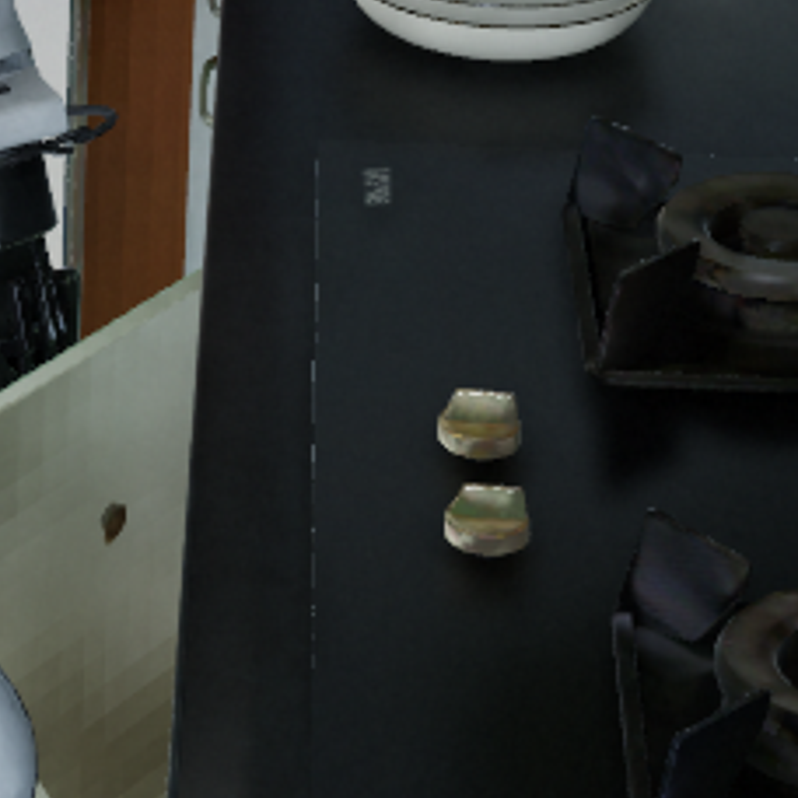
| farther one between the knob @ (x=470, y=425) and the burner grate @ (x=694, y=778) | the knob |
